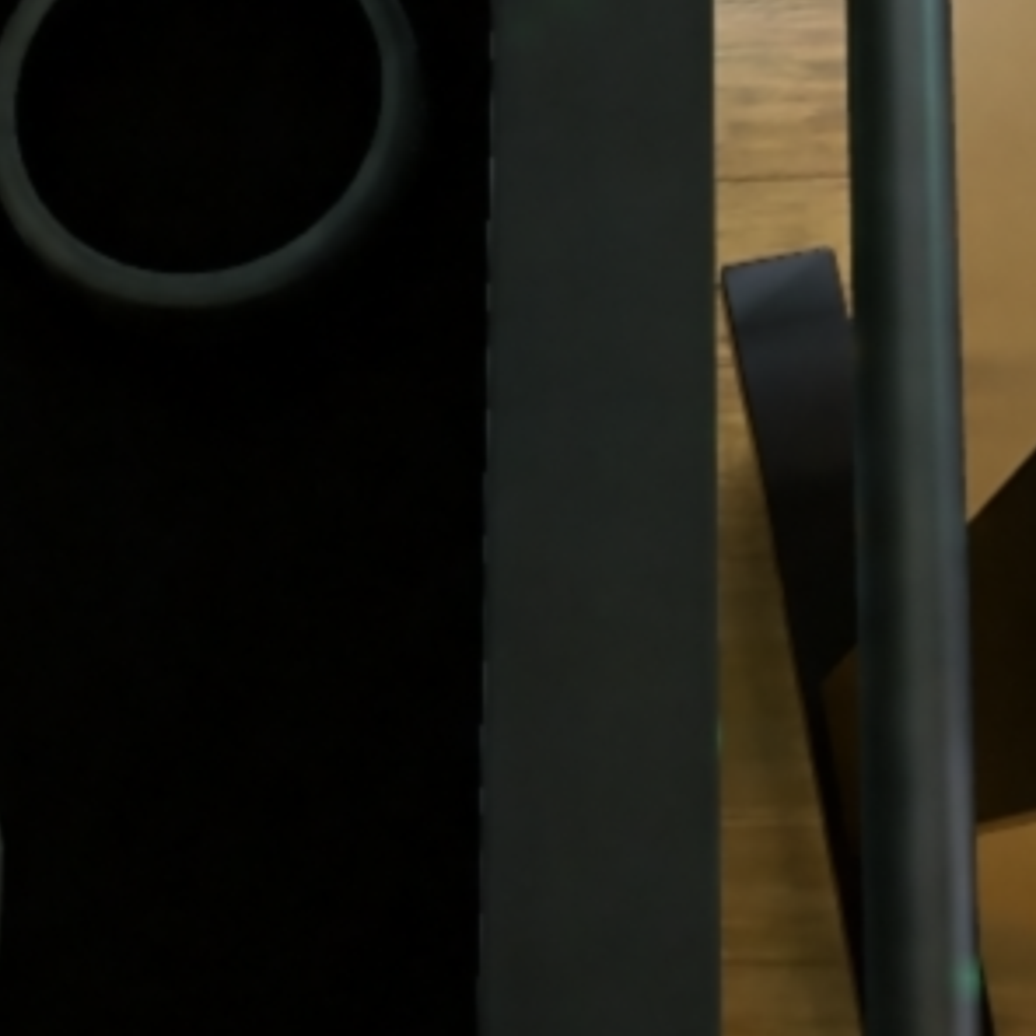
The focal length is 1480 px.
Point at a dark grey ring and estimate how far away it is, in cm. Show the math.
Location: (246, 309)
Endpoints: (10, 219), (407, 21)
Span in pixels = sqrt((407 - 10)^2 + (219 - 21)^2) = 444 px
Physical span: about 8.6 cm
Distance = focal length * physical span / span in pixels = 1480 * 8.6 / 444 = 28.7 cm
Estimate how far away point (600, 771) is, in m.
0.141
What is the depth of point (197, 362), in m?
0.298
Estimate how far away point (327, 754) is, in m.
0.285
